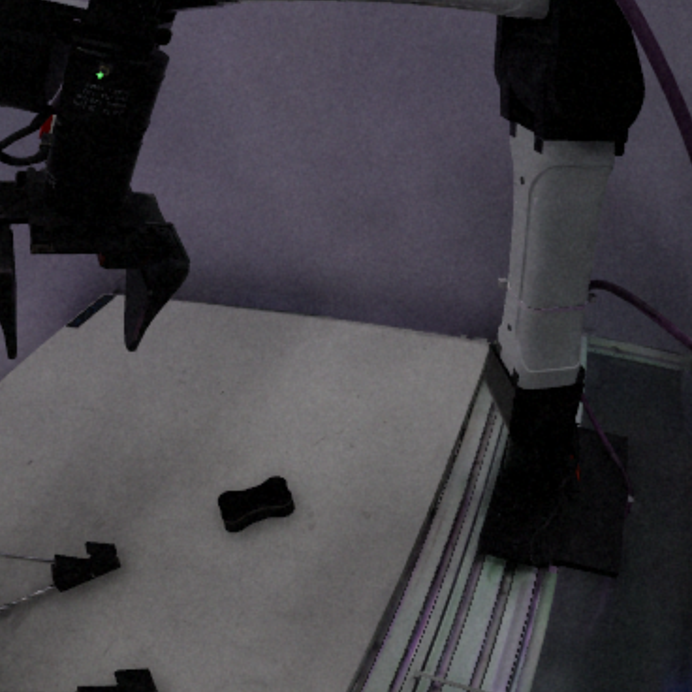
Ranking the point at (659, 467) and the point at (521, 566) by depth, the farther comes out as the point at (659, 467).
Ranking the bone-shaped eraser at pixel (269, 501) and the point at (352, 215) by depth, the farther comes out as the point at (352, 215).
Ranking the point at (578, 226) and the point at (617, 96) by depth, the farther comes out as the point at (578, 226).
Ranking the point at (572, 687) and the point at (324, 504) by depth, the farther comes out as the point at (324, 504).
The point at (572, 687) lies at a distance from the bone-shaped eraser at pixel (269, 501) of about 33 cm.
